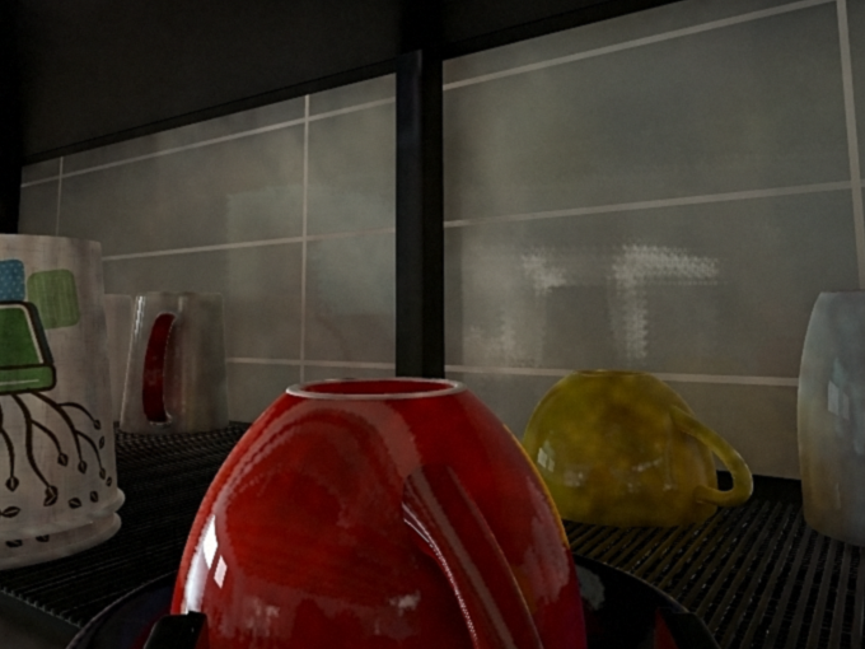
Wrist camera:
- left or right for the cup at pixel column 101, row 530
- left
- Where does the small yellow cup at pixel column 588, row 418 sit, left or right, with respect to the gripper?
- right
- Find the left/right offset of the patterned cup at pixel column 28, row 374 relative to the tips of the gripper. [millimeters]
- 150 mm left
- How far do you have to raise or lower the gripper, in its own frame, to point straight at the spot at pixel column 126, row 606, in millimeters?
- 27 mm down
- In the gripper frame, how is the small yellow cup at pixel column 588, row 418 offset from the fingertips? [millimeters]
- 77 mm right, 42 mm down and 213 mm forward
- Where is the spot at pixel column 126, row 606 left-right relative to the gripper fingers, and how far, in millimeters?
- 70 mm left
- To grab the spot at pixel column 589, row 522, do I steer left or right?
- right
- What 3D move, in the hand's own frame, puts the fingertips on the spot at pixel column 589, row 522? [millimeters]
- 75 mm right, 83 mm down and 195 mm forward
